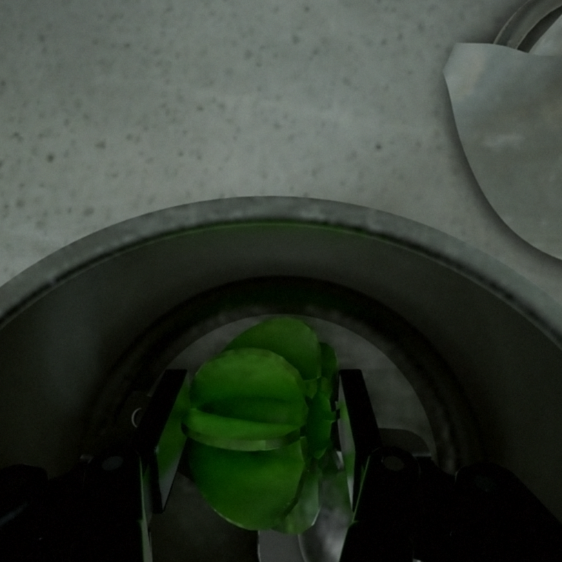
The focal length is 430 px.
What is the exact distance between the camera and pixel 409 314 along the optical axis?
15.8cm

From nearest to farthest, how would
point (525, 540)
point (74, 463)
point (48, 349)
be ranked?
point (525, 540) → point (48, 349) → point (74, 463)

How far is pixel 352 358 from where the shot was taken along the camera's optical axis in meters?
0.182

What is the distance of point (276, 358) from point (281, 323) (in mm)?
23

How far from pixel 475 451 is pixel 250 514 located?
0.102 m

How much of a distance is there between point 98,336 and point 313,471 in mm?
77

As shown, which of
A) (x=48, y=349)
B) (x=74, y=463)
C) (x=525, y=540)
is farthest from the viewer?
(x=74, y=463)

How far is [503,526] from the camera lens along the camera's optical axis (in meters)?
0.084

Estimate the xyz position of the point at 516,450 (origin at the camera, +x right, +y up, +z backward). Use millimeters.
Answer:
(76, -54, -141)

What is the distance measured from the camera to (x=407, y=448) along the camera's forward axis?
0.110m

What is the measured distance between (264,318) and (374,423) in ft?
0.258

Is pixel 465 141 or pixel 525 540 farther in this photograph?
pixel 465 141

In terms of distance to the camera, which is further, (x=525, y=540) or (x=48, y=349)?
(x=48, y=349)

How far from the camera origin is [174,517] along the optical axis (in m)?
0.178

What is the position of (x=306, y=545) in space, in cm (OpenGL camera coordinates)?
(1.0, -10.1, -17.0)

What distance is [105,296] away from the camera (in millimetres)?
114

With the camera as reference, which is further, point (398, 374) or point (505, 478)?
point (398, 374)

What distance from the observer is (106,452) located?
0.339 feet

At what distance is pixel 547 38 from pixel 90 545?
217 millimetres

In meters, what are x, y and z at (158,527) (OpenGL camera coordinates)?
(-0.049, -0.098, -0.178)

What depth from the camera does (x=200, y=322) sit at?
18.5 cm

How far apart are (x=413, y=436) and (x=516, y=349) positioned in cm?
3.4

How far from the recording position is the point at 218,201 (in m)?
0.087
